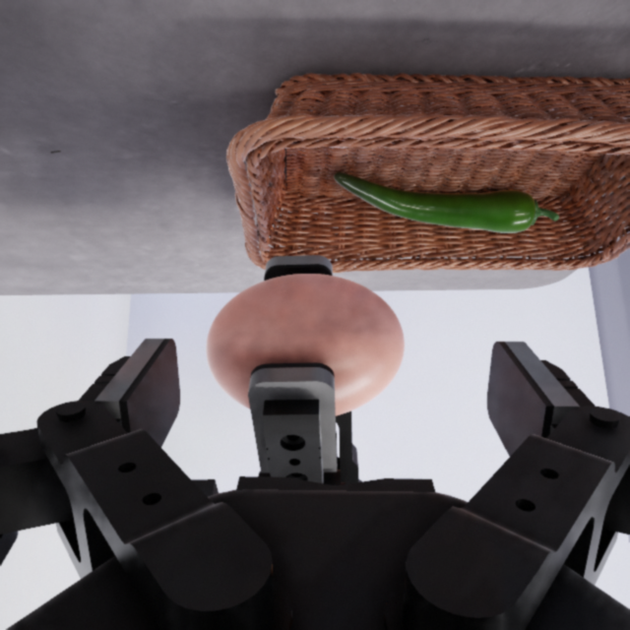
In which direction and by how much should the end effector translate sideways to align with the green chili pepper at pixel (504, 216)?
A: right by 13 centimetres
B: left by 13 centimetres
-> A: right by 13 centimetres
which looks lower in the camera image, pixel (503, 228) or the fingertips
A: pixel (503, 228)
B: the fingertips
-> B: the fingertips
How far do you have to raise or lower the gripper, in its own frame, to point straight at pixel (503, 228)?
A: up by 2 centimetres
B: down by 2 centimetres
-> B: down by 2 centimetres
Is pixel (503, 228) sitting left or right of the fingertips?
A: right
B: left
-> A: right
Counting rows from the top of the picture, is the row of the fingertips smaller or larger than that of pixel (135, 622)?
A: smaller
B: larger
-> A: smaller
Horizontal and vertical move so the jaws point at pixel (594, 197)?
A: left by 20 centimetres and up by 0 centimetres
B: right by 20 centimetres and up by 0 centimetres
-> B: right by 20 centimetres and up by 0 centimetres
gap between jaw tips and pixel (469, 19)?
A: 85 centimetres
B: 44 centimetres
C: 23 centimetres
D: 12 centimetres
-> C: 23 centimetres
